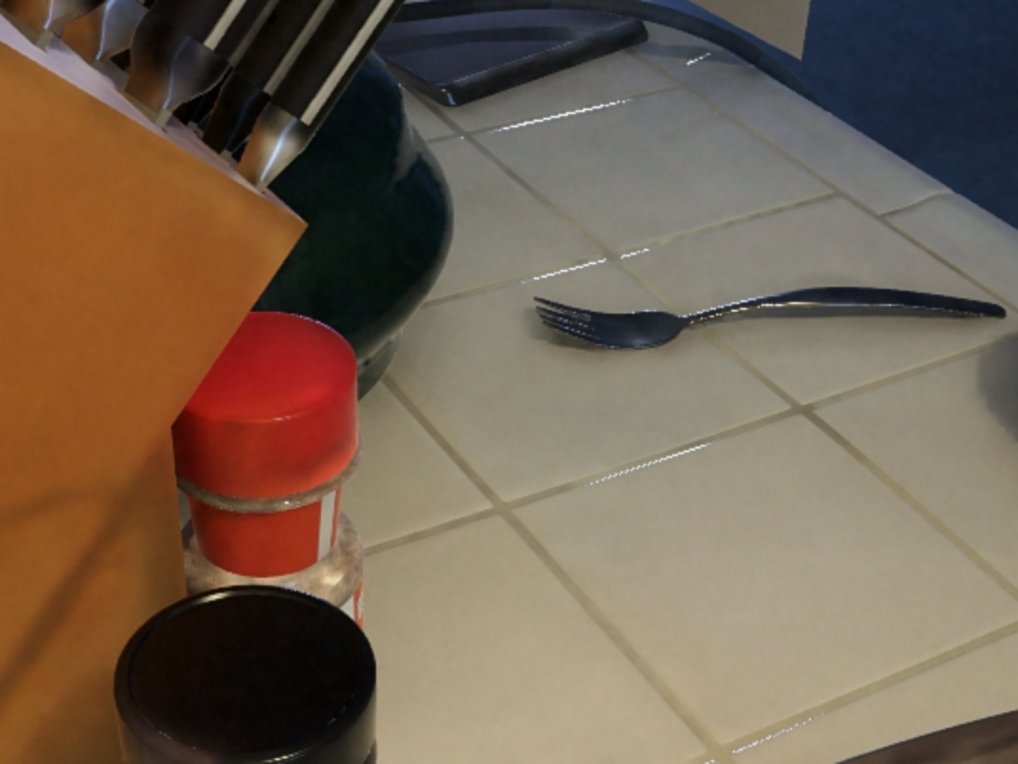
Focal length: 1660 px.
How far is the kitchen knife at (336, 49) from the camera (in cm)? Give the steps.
True size ≈ 1.1 cm
Endpoints: (313, 34), (360, 66)
Size in pixels = sqrt((360 - 313)^2 + (66 - 34)^2) = 57 px
Depth = focal length * true size / size in pixels = 1660 * 1.1 / 57 = 32.0 cm
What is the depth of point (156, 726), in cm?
27.9
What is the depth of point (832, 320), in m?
0.587
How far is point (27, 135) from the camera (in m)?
0.288
